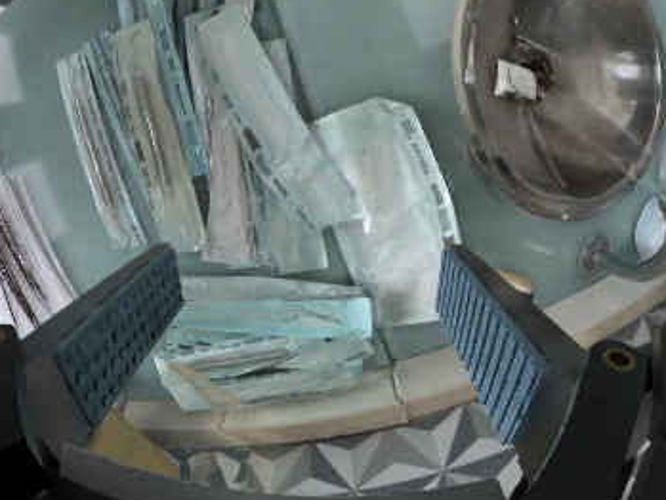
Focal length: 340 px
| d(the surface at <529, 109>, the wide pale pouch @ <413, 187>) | 233 millimetres |
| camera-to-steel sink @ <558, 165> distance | 329 millimetres |
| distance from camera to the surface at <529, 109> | 339 millimetres |
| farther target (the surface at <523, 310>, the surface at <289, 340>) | the surface at <289, 340> |
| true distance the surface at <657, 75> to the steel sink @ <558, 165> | 171 millimetres |
